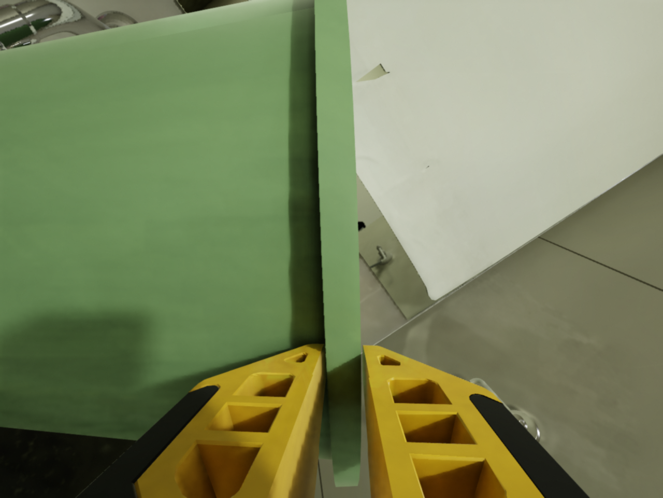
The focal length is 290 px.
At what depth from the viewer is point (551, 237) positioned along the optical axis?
1.937 ft

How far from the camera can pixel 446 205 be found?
1.770 feet

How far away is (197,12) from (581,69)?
24.19 inches

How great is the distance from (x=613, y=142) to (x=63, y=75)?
77.0 centimetres

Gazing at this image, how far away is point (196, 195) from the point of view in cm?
9.1

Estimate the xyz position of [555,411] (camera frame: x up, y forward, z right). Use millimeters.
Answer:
(-211, 384, 291)

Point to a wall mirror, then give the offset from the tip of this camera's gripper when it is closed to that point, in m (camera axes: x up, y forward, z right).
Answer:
(371, 247), offset (0.037, 0.457, 0.070)

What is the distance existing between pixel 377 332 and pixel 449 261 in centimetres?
21.4

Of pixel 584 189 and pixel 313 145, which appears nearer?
pixel 313 145

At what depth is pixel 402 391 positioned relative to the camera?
0.070m

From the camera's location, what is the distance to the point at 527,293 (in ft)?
1.744

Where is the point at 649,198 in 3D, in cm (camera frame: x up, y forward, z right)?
(9.1, 53.2, 57.3)

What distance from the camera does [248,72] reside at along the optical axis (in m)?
0.098

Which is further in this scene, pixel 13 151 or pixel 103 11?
pixel 103 11

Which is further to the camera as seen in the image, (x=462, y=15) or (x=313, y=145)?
(x=462, y=15)

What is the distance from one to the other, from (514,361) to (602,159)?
42.1 cm

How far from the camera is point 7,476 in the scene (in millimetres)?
311

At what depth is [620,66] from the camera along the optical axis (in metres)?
0.491
